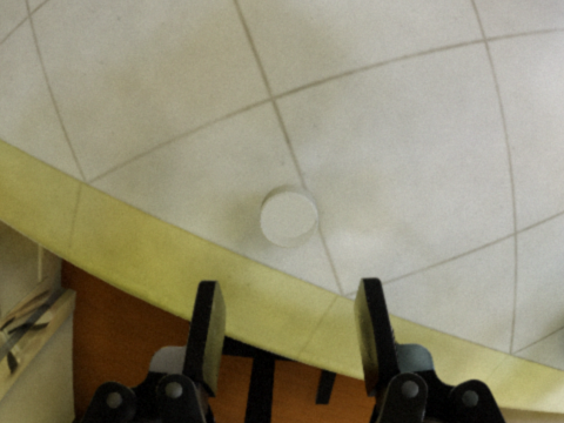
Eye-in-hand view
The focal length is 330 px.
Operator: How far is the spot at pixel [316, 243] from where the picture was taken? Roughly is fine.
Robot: approximately 0.16 m
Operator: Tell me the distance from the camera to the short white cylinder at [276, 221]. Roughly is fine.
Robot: approximately 0.14 m
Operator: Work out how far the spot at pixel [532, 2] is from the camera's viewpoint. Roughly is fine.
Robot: approximately 0.11 m
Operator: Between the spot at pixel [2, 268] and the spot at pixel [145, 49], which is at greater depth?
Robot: the spot at pixel [2, 268]
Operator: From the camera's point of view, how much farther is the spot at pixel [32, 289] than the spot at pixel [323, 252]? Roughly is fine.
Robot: approximately 0.84 m
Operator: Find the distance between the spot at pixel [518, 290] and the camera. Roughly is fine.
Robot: approximately 0.17 m
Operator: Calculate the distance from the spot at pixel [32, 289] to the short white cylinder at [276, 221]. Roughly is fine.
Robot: approximately 1.35 m
